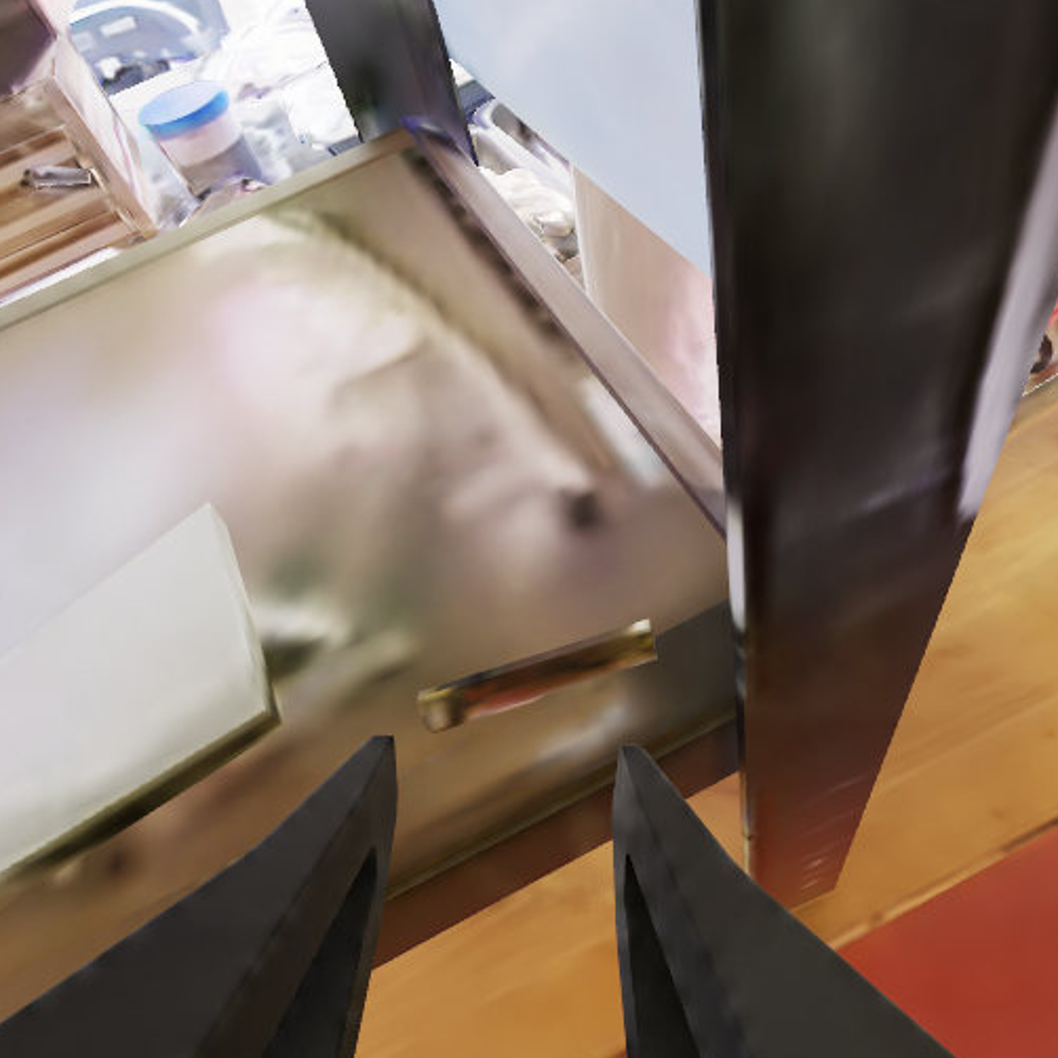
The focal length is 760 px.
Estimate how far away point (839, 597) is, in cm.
12.0
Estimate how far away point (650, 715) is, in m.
0.150
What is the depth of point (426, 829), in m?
0.147
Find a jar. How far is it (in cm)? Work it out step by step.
Position in the image: (216, 135)
Edge pixels: (174, 88), (218, 187)
Span in pixels = √((218 - 174)² + (187 - 88)²) = 108 px
Physical span ≈ 13.7 cm
Depth = focal length × physical span / span in pixels = 760 × 13.7 / 108 = 96.4 cm
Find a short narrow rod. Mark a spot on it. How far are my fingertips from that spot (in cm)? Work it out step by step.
Where the fingertips would meet: pixel (506, 773), depth ≈ 11.1 cm
Short narrow rod: pixel (468, 702), depth ≈ 15.4 cm
Forward = object depth - fingertip depth = 15.4 - 11.1 = 4.3 cm
Right of the fingertips ≈ -1.0 cm
Down from the fingertips ≈ -0.2 cm
Distance = √(forward² + right² + down²) = √(4.3² + (-1.0)² + (-0.2)²) = 4.4 cm
